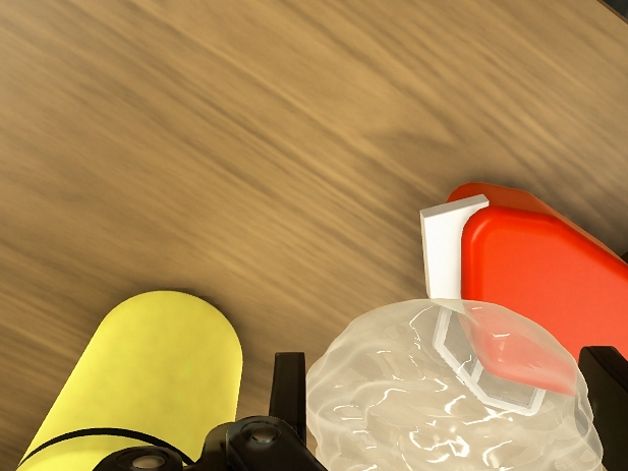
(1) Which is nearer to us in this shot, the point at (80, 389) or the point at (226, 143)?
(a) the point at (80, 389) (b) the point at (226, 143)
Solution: a
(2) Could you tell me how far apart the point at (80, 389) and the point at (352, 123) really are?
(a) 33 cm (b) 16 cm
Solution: b
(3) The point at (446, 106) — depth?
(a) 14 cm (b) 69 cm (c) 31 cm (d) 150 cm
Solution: c
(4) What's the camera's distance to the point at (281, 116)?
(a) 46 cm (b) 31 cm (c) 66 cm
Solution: b
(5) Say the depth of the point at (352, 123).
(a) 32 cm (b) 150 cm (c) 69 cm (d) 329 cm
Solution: a
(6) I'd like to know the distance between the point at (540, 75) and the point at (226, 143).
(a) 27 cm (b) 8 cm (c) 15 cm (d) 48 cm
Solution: c
